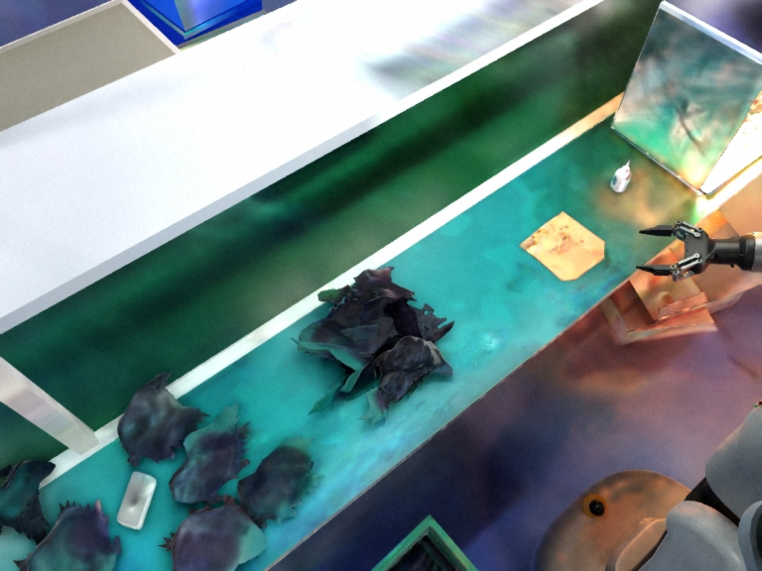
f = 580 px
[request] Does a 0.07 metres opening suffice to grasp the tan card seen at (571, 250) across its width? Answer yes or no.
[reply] No.
